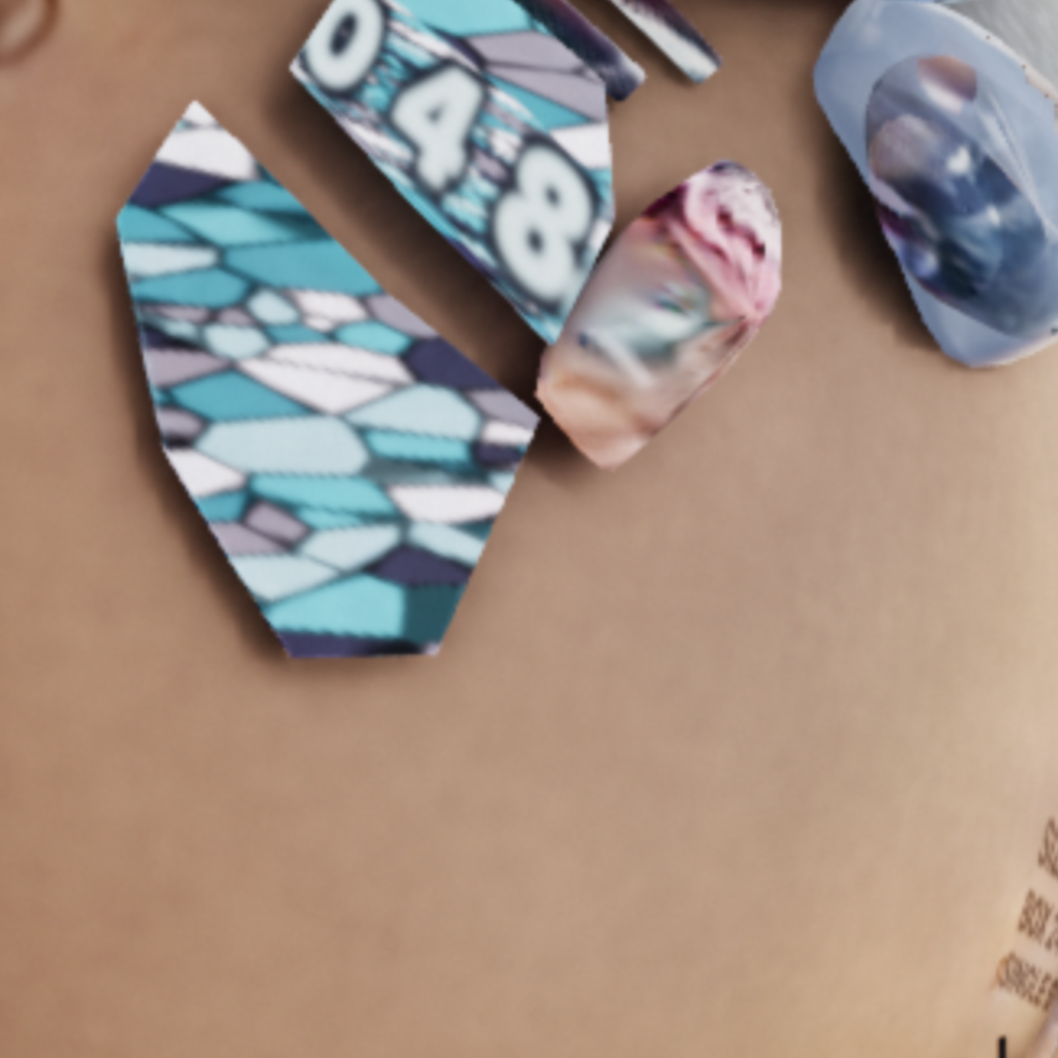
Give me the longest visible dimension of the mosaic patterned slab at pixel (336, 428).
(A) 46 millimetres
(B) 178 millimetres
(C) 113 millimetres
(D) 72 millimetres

C

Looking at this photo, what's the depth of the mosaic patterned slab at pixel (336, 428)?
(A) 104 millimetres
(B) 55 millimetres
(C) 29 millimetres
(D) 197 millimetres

D

